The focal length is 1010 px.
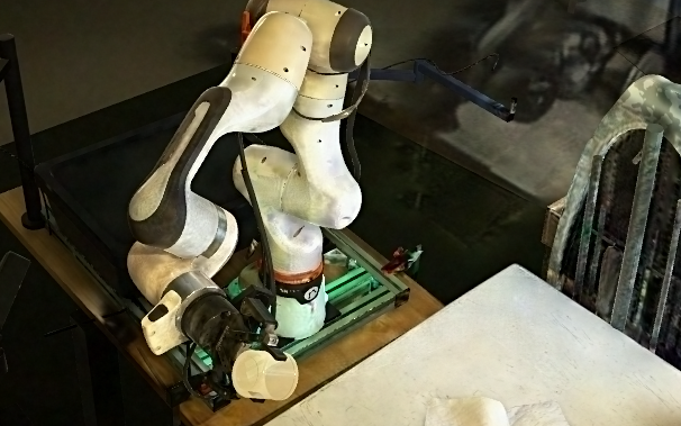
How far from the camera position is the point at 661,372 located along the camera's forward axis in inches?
73.30

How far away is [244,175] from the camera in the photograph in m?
1.722

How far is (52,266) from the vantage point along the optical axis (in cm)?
222.4

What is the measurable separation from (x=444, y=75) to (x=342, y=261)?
502 millimetres

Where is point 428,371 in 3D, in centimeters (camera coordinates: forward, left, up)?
(184.2, -16.1, -28.8)

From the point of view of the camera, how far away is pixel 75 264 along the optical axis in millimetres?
2235

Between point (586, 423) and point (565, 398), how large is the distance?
6.2 cm

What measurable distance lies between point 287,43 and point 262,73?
0.062 m

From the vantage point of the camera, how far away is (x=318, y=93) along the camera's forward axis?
1.756 metres

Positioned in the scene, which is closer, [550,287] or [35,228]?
[550,287]

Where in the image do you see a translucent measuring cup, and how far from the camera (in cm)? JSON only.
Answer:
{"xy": [247, 373], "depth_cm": 135.3}

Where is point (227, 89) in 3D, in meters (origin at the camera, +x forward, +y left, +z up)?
(1.516, 0.168, 0.185)

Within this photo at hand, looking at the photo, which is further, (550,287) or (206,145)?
(550,287)

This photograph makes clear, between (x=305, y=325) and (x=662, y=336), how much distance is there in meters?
0.700

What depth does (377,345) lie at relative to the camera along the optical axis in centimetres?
210.0

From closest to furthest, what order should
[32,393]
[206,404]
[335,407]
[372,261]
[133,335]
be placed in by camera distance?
[335,407] < [206,404] < [133,335] < [372,261] < [32,393]

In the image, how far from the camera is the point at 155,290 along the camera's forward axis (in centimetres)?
150.9

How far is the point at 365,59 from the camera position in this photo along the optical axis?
171.7 cm
